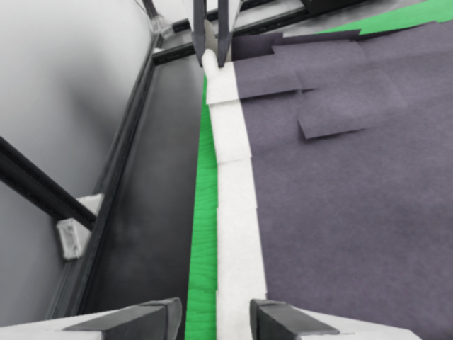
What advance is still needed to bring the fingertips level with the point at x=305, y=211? 4 cm
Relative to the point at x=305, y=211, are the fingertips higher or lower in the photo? lower
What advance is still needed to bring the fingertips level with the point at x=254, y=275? 3 cm
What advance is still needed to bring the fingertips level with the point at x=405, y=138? 6 cm
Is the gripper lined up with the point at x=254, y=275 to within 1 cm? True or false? false
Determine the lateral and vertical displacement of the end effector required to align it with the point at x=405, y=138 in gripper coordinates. right 13 cm, up 9 cm
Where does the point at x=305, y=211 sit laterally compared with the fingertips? right 6 cm
